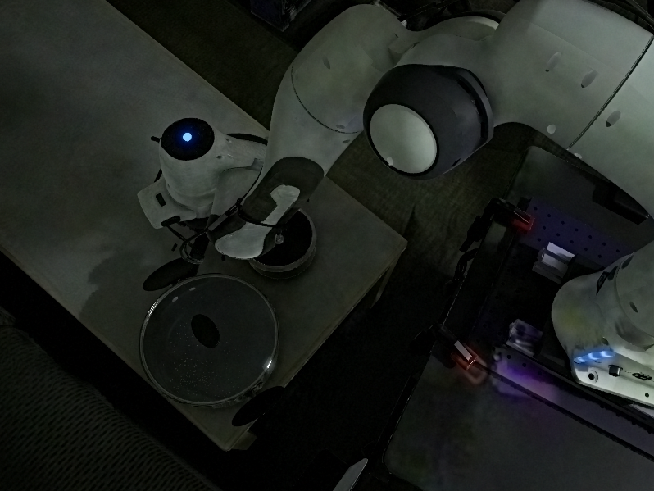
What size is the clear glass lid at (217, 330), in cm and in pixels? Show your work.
Actual size ≈ 23.2 cm
Edge pixels: (158, 390), (259, 289)
Size in pixels = √((259 - 158)² + (390 - 289)²) = 143 px
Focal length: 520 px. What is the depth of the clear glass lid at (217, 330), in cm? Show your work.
Distance from the camera = focal length × actual size / size in pixels = 520 × 23.2 / 143 = 84.4 cm
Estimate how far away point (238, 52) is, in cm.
179.2
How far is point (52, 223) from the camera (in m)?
1.035
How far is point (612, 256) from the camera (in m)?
0.842
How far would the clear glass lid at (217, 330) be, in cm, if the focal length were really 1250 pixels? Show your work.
Distance from the camera = focal length × actual size / size in pixels = 1250 × 23.2 / 143 = 202.8 cm
